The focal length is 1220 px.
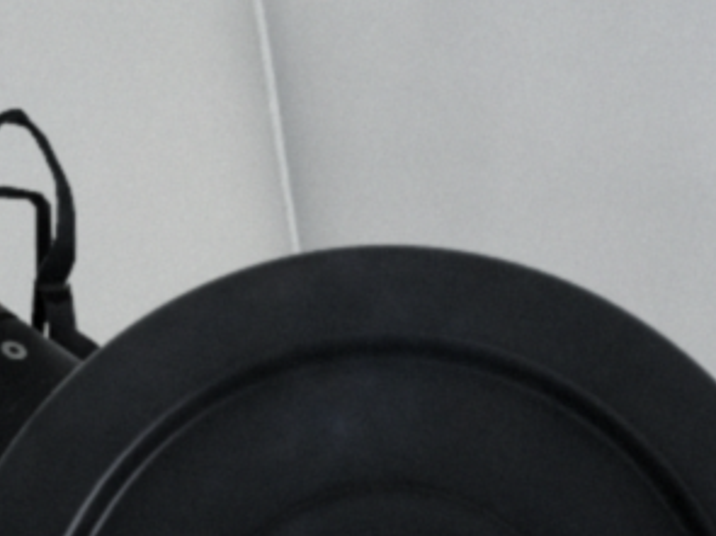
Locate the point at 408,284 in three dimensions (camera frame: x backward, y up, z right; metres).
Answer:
(-0.128, -0.002, 0.005)

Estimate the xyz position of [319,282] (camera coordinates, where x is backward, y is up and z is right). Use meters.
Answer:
(-0.128, -0.002, -0.004)

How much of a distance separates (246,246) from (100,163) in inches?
5.59

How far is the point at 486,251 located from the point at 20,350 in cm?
56.2

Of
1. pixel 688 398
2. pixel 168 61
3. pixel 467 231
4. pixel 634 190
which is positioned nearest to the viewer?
pixel 688 398

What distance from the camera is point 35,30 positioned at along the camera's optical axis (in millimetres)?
814

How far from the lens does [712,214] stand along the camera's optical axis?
0.641 m

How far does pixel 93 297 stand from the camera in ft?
2.891

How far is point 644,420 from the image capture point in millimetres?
123

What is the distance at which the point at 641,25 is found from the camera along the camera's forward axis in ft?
2.097

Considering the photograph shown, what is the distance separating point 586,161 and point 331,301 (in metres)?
0.592

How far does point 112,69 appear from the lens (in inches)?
33.58

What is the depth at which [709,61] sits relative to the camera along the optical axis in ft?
2.010

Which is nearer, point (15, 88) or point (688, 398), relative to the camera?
point (688, 398)

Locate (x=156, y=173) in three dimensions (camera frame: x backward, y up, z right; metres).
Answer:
(-0.891, 0.069, -0.148)

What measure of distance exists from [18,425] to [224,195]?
2.271 feet

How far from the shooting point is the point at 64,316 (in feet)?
0.966

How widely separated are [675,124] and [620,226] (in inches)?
3.01

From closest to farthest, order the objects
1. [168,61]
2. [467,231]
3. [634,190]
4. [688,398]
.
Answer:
[688,398] < [634,190] < [467,231] < [168,61]

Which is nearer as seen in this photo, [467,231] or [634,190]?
[634,190]

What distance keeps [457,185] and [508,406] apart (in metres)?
0.678

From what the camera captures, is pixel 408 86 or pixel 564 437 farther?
pixel 408 86

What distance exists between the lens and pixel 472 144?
77.4cm
